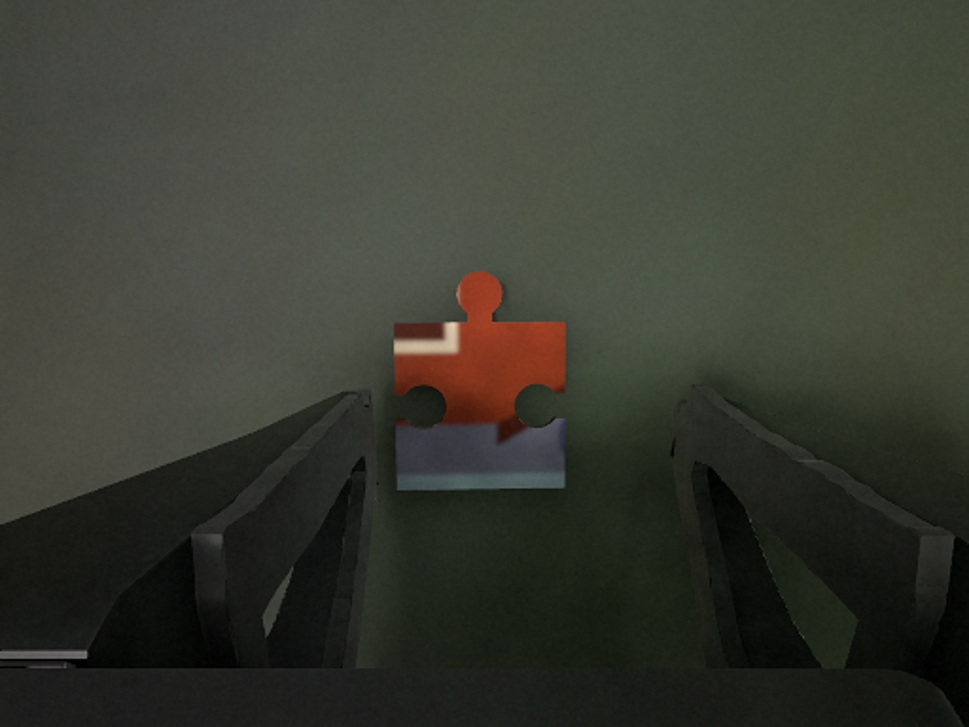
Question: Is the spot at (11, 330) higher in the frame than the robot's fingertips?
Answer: Yes.

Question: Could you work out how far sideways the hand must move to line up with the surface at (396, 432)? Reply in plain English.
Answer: Best guess: 2.2 cm to the left.

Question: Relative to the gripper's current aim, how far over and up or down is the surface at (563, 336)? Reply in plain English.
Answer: You'd go 0.7 cm to the right and 0.7 cm up.

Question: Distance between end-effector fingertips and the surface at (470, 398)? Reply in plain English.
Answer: 1.5 cm in a straight line.

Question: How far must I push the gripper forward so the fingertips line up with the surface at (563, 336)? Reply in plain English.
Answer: Approximately 1.7 cm.

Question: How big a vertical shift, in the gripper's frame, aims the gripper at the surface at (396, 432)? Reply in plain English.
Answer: Should be 0.9 cm down.

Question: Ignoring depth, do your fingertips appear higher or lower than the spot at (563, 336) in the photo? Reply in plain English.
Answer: The fingertips are lower in the photo.

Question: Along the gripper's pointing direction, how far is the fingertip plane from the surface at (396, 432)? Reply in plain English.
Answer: Looks like 0.9 cm.

